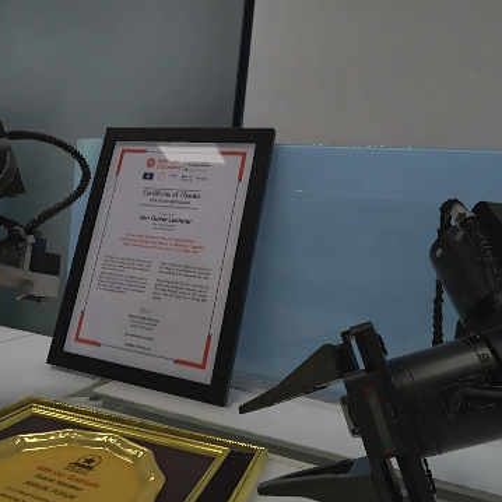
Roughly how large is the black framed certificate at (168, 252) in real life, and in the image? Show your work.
True size ≈ 33.2 cm
Opposite edges: (135, 385), (200, 127)
Size in pixels = √((200 - 135)² + (385 - 127)²) = 266 px
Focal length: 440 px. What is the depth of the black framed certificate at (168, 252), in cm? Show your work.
Depth = focal length × true size / size in pixels = 440 × 33.2 / 266 = 54.9 cm
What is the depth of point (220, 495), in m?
0.313
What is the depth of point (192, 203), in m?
0.553
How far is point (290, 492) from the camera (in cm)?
25.3
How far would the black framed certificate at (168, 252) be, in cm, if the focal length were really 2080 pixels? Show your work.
Depth = focal length × true size / size in pixels = 2080 × 33.2 / 266 = 259.6 cm
